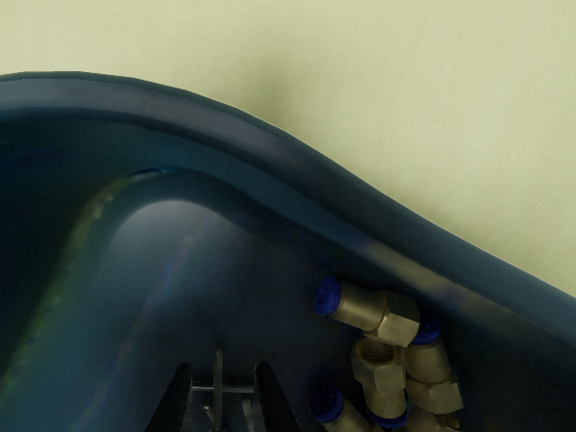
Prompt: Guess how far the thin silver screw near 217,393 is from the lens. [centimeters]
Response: That's 10.4 centimeters.

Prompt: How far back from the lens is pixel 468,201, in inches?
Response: Around 4.5 inches.

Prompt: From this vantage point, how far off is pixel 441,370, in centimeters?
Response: It's roughly 10.9 centimeters from the lens.

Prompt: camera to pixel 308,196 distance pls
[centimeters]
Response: Close to 3.5 centimeters.

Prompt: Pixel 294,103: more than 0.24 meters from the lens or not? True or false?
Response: false

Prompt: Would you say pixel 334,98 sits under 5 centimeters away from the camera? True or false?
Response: false

